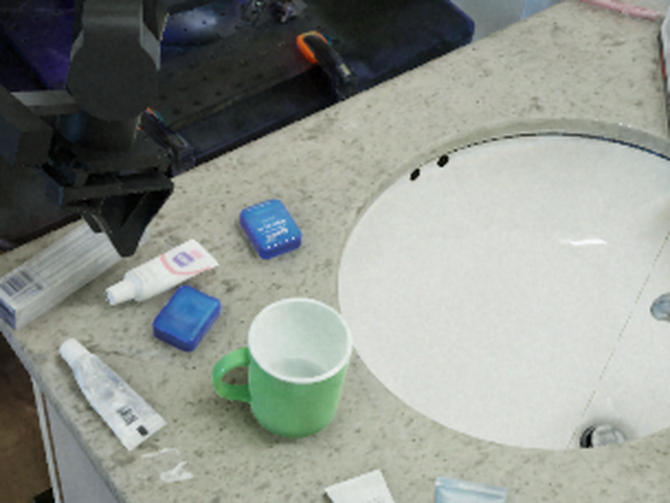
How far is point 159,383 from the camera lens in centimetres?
93.4

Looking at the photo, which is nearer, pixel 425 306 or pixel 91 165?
pixel 91 165

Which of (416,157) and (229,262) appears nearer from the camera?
(229,262)

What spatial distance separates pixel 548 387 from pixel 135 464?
0.432 m

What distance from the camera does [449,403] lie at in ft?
3.599

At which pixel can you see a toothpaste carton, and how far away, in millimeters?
[88, 255], 971 millimeters

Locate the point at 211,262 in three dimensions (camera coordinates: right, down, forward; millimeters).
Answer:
(-105, 9, 1014)

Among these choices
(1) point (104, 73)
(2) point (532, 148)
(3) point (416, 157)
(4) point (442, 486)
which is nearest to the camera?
(1) point (104, 73)

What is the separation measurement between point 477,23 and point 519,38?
2.056ft

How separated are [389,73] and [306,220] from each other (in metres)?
0.313

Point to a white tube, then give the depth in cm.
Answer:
(183, 266), 99.8 cm

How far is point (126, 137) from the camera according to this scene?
0.844 meters

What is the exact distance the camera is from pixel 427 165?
1.164 meters

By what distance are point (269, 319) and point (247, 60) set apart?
46.4cm

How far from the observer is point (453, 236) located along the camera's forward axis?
1.196 metres

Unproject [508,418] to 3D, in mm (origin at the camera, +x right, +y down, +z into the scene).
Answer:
(162, 156, 1107)

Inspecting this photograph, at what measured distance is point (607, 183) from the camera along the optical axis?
47.87 inches

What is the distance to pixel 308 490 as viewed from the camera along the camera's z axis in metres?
0.885

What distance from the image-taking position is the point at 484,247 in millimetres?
1202

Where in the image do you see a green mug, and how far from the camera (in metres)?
[297, 330], 0.915 metres
